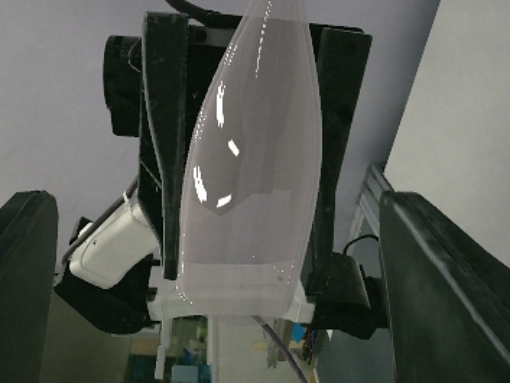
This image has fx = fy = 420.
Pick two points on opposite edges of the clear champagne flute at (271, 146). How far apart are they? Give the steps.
Real size: about 4.8 cm
Edge pixels: (192, 135), (321, 154)
Apparent size = sqrt((321 - 192)^2 + (154 - 135)^2) = 130 px
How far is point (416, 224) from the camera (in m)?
0.091
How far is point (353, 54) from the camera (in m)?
0.199
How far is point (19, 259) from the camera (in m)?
0.086
